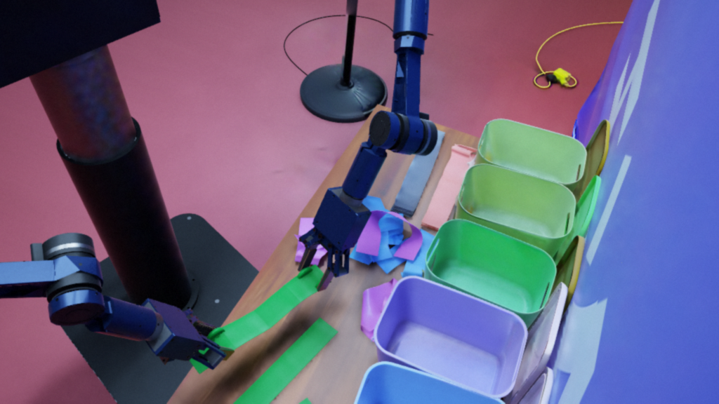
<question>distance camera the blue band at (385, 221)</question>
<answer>Approx. 132 centimeters</answer>
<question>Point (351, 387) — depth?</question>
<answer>Approx. 108 centimeters</answer>
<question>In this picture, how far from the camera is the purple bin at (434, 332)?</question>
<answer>Approx. 116 centimeters</answer>
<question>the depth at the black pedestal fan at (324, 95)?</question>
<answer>Approx. 271 centimeters</answer>
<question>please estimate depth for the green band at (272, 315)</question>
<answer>Approx. 107 centimeters</answer>
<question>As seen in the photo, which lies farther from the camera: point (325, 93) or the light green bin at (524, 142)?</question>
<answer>Point (325, 93)</answer>
